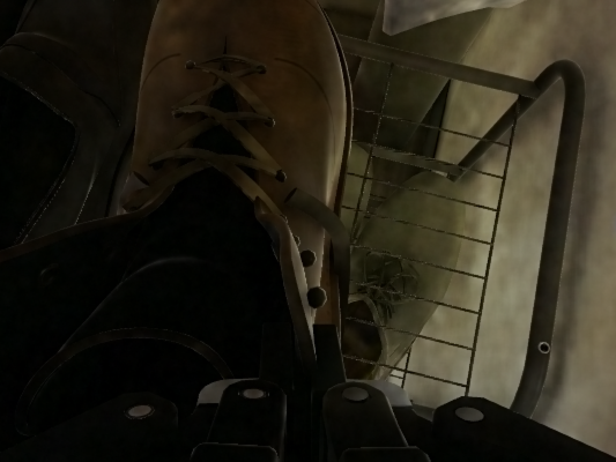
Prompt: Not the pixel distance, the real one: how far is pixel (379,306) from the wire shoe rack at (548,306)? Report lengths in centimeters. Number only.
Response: 18.7

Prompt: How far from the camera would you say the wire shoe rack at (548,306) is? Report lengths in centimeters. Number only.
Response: 35.8

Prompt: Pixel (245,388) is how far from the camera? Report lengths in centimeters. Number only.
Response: 10.6

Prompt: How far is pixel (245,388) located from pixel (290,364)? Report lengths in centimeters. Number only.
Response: 1.8

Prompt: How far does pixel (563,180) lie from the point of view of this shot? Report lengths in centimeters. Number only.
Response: 37.9

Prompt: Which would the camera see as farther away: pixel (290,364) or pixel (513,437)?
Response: pixel (290,364)

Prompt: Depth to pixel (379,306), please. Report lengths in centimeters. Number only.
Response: 52.5

